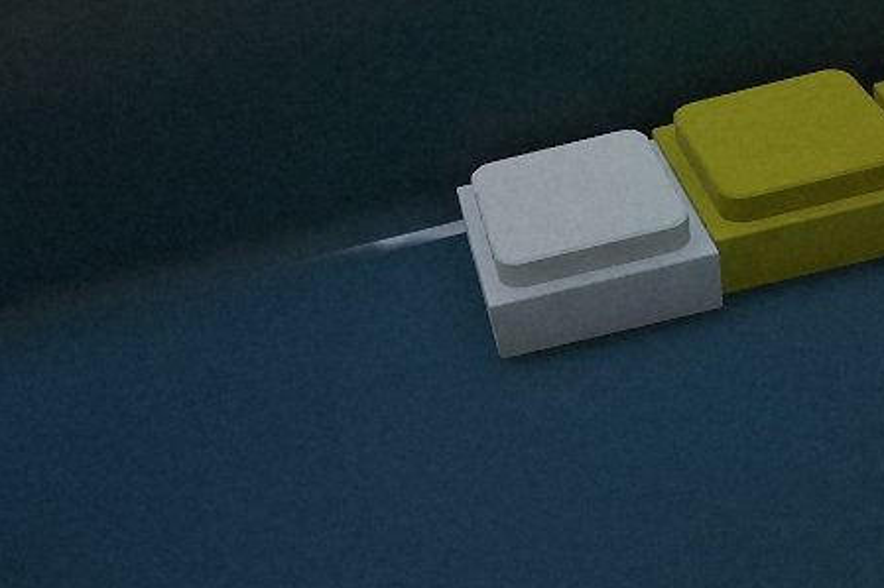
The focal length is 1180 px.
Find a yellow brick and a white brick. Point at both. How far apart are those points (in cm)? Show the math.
Yellow brick: pixel (751, 172), depth ≈ 16.1 cm
White brick: pixel (546, 282), depth ≈ 15.9 cm
Difference across the image ≈ 3.2 cm
Depth difference = 16.1 - 15.9 = 0.2 cm
Distance = √(difference across the image² + depth difference²) = √(3.2² + 0.2²) = 3.2 cm
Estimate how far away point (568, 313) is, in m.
0.160
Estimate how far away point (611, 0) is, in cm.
18.2
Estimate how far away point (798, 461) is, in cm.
13.7
